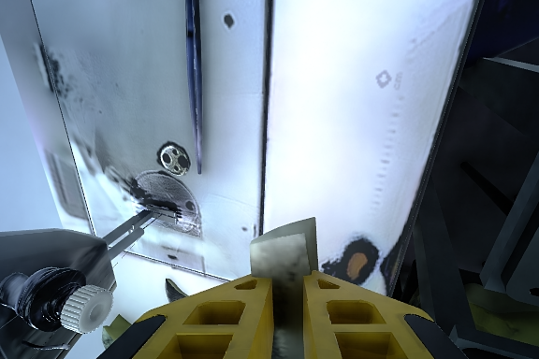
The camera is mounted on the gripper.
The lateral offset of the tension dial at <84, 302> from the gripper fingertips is 3.3 inches to the left.
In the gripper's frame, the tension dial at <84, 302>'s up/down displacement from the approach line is 1.1 inches down.
